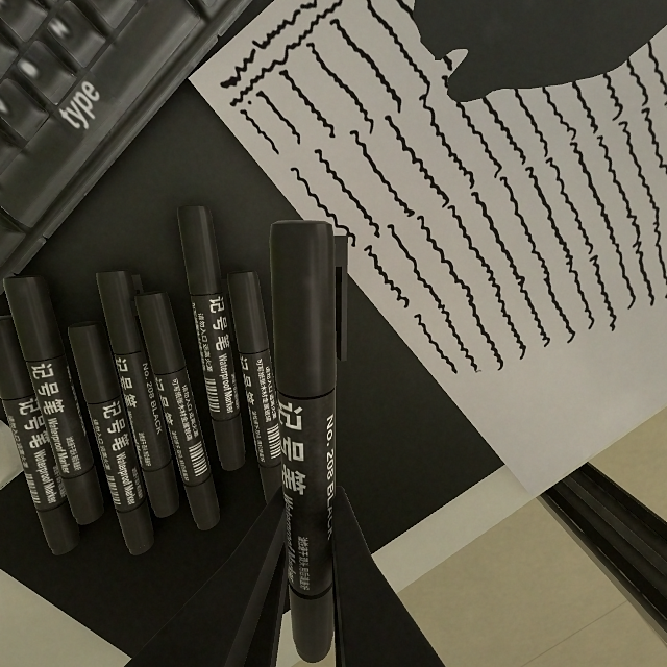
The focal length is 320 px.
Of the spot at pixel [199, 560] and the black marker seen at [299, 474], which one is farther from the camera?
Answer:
The spot at pixel [199, 560]
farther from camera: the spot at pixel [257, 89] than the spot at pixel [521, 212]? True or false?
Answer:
False
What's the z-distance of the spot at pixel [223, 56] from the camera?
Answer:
13.6 cm
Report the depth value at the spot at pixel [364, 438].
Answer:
19.2 cm
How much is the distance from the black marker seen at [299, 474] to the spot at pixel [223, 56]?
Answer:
16.7 cm
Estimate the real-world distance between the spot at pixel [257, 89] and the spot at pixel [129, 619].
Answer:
32.5 cm
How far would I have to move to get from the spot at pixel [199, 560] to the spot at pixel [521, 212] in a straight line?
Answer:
27.9 cm
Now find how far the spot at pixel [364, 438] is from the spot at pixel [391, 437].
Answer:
1.6 cm
